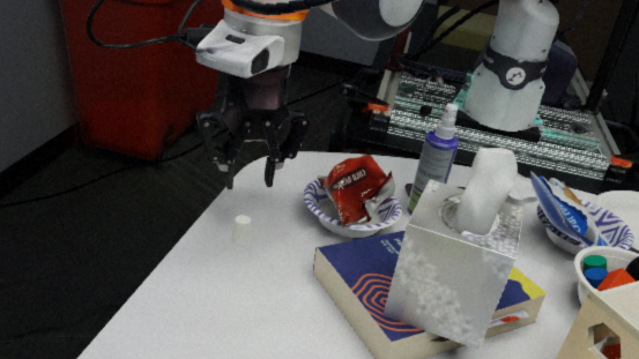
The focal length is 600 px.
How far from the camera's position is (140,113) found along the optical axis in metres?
2.223

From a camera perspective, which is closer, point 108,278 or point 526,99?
point 526,99

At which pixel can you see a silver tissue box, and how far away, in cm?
[459, 278], 62.5 cm

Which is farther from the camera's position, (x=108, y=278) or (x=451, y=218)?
(x=108, y=278)

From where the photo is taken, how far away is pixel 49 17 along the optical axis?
2.178 m

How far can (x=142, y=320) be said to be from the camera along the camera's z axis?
2.251 ft

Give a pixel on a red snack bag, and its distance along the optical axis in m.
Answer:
(354, 188), 0.860 m

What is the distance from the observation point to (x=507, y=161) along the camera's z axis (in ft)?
1.969

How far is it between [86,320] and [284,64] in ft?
4.290

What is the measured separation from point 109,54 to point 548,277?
174.3 cm

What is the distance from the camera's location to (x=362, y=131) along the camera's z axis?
3.937ft

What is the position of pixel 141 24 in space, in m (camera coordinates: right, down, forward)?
(-0.590, -0.513, 2.031)

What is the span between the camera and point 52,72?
226.8cm

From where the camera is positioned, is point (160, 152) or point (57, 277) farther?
point (160, 152)

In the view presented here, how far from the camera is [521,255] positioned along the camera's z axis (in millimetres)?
909

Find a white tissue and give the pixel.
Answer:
[487,178]

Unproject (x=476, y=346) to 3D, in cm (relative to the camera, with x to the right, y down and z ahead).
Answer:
(17.4, 18.5, 65.4)

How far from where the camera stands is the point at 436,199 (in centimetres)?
67.1

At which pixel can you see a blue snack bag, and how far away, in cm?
(550, 202), 88.5 cm

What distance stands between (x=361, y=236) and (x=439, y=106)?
494 mm

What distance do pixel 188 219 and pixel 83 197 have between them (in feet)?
1.305
